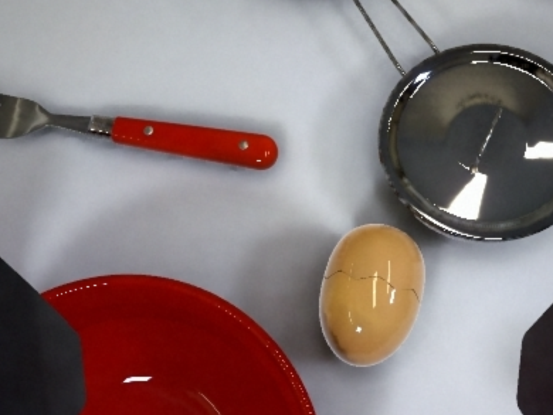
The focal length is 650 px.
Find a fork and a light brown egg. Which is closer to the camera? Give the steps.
Fork: pixel (179, 139), depth ≈ 32.8 cm
Light brown egg: pixel (356, 332), depth ≈ 26.7 cm
Compare the depths: 26.7 < 32.8
Closer: light brown egg
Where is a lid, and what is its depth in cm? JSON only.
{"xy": [508, 140], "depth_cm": 29.9}
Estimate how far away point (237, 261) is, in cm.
32.2
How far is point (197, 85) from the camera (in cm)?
35.1
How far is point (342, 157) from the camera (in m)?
0.333
